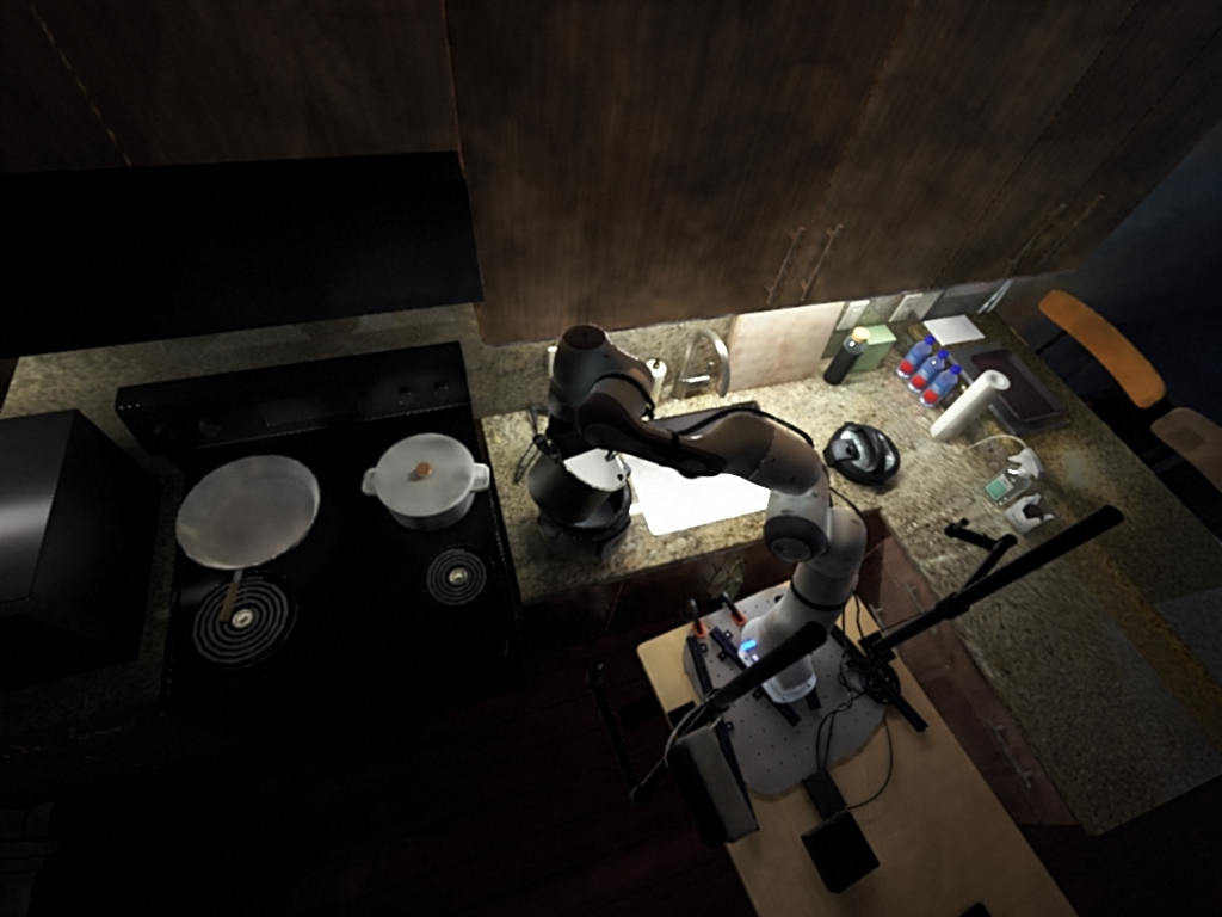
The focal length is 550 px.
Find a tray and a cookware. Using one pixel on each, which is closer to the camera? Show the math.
Tray: pixel (1024, 393), depth ≈ 183.7 cm
Cookware: pixel (438, 478), depth ≈ 137.2 cm
Comparison: 137.2 < 183.7
Closer to the camera: cookware
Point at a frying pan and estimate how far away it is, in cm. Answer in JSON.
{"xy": [247, 511], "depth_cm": 139.5}
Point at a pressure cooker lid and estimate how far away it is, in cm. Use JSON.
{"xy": [866, 466], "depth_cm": 170.9}
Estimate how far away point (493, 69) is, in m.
0.703
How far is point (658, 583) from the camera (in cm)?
174.8
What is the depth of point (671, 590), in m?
1.861
